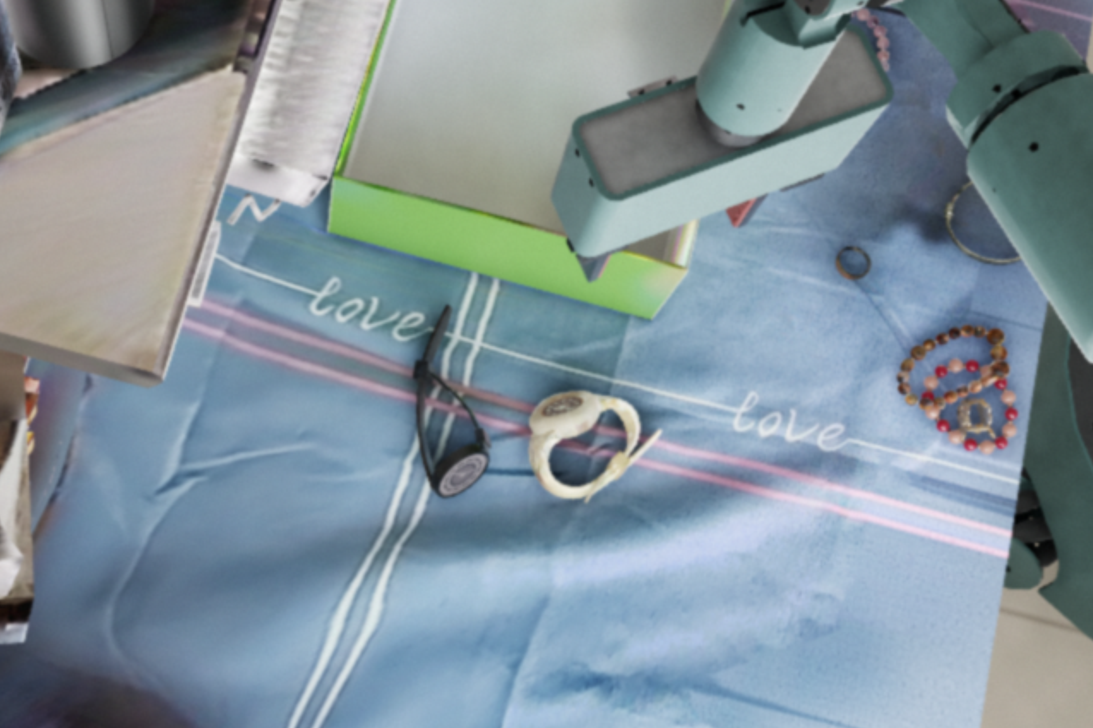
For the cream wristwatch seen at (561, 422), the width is 6.6 centimetres.
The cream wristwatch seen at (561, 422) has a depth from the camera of 98.8 centimetres.
